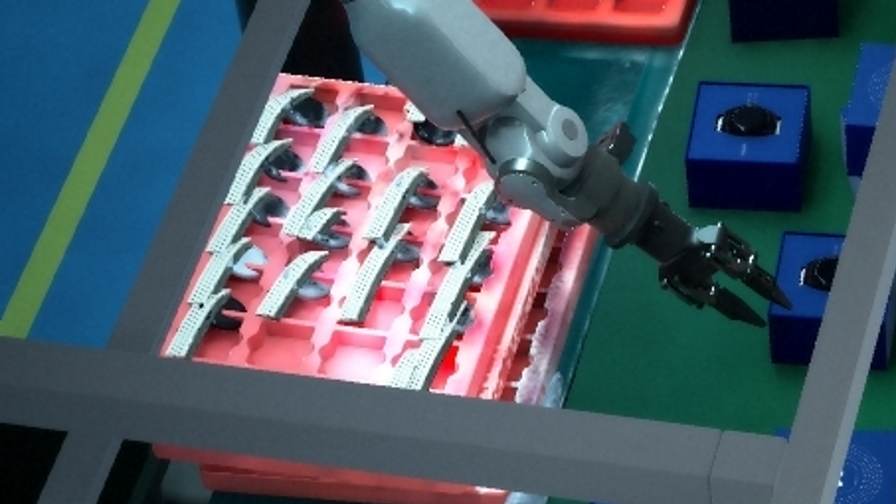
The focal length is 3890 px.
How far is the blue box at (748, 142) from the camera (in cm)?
435.3
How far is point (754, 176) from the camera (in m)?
4.131
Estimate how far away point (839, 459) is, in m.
2.368
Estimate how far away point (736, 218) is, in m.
4.165
